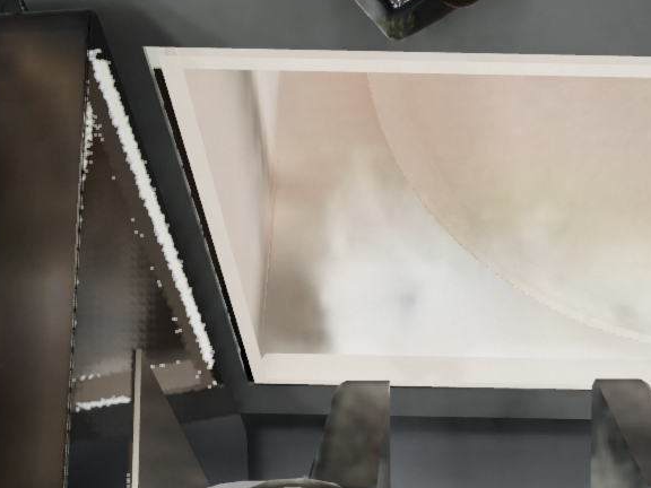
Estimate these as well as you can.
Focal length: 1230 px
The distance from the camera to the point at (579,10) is 0.27 metres.
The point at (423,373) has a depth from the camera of 0.48 metres.
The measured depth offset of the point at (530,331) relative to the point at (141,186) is 0.18 metres.
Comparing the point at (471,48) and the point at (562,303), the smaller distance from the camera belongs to the point at (471,48).
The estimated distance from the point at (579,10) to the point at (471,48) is 0.03 metres.
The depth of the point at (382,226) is 0.51 metres.
